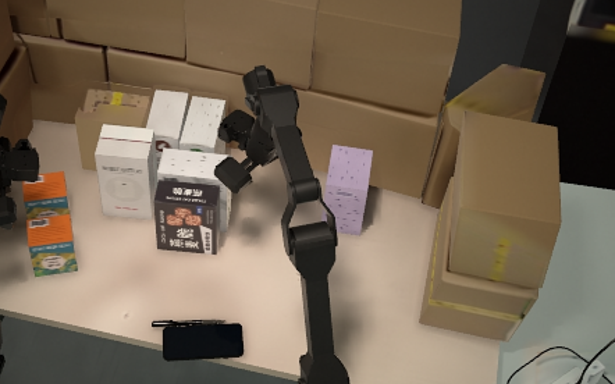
What's the depth of the black snack box at pixel (195, 208) in this frame, in cm? Digits only.
Answer:
195
Camera distance of the lilac dotted box at pixel (341, 203), in cm? Digits only.
Answer:
205
Using depth, how far is the orange teal drink box at pixel (43, 252) from the surface at (323, 262), in cm? Digits only.
Answer:
60
Could you estimate how far the orange teal drink box at pixel (43, 252) is from the camera, in cm? Digits only.
Answer:
195
